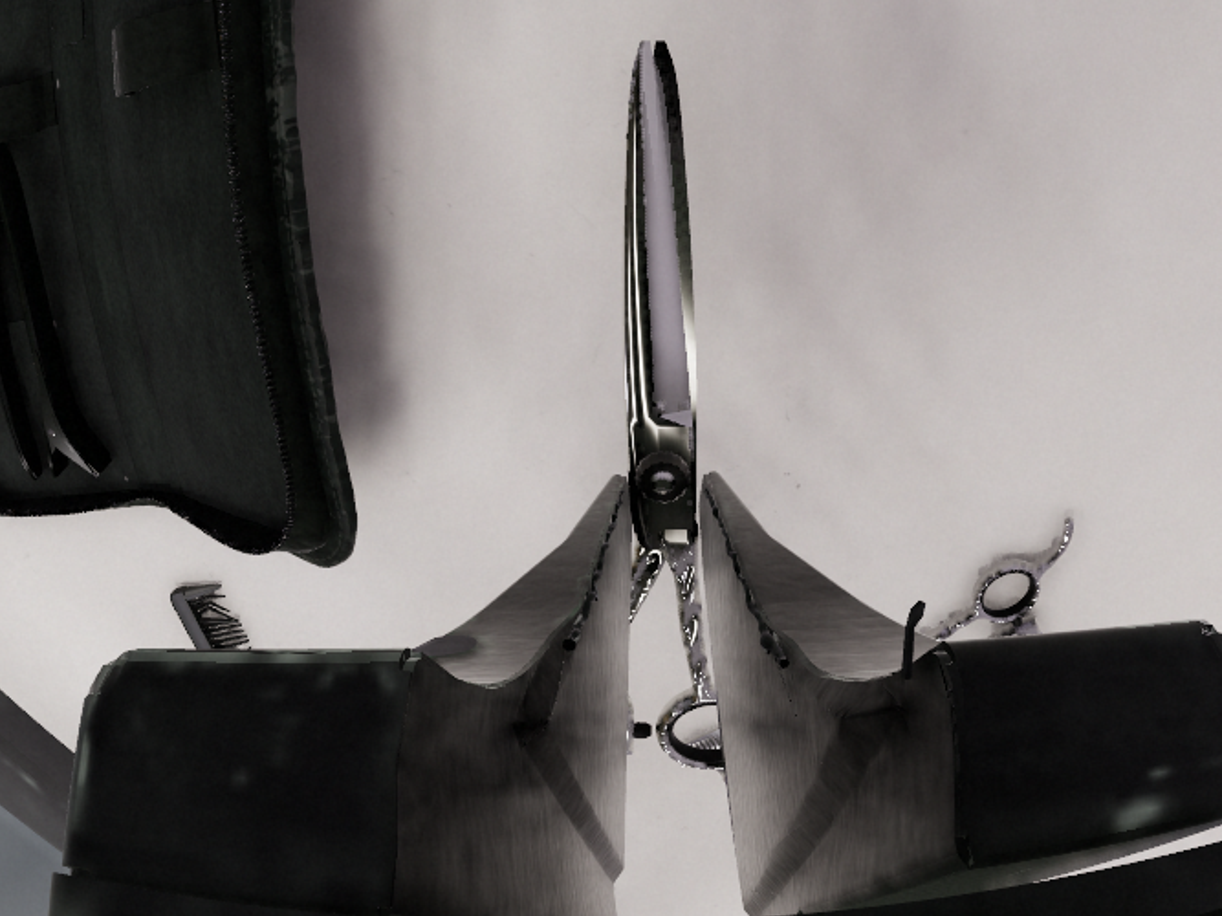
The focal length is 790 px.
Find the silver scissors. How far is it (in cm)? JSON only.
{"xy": [647, 308], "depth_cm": 12.5}
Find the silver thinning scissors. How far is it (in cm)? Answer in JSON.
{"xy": [949, 629], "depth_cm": 27.0}
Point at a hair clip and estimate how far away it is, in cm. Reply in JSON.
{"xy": [57, 389], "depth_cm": 19.1}
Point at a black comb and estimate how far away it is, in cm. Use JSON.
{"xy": [195, 623], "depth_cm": 25.6}
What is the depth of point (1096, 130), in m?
0.18
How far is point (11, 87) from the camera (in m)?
0.14
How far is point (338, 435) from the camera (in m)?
0.17
